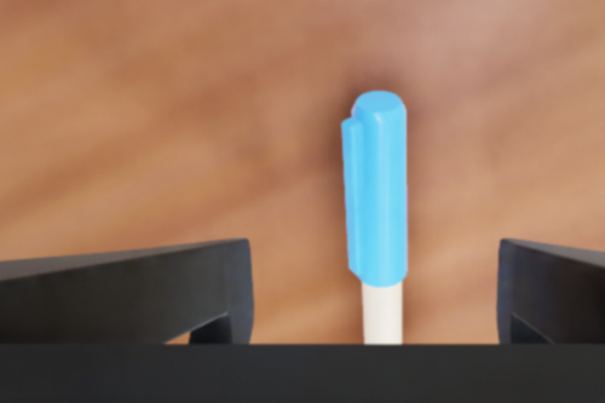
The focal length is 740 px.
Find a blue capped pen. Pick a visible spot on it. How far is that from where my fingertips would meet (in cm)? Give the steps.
Where the fingertips would meet: at (375, 277), depth: about 11.8 cm
Blue capped pen: at (368, 249), depth: about 13.2 cm
Ahead = object depth - fingertip depth = 13.2 - 11.8 = 1.4 cm
Right of the fingertips: about -0.2 cm
Down from the fingertips: about -0.2 cm
Distance = sqrt(ahead^2 + right^2 + down^2) = sqrt(1.4^2 + (-0.2)^2 + (-0.2)^2) = 1.4 cm
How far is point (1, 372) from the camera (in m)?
0.036
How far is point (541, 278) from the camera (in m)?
0.084
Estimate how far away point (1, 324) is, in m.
0.050
